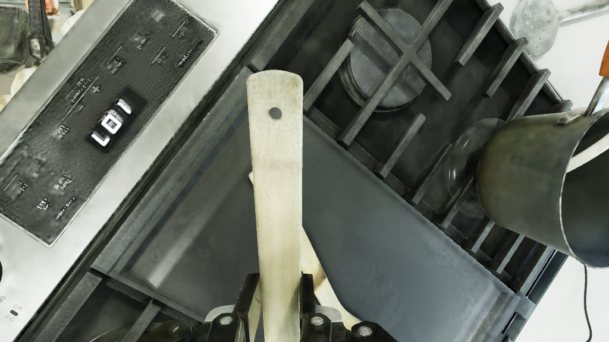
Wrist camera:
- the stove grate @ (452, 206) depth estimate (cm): 41.1
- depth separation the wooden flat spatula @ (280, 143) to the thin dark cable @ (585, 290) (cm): 38.0
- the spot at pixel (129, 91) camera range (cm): 30.7
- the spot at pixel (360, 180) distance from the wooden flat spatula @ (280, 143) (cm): 23.2
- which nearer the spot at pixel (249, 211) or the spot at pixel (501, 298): spot at pixel (249, 211)
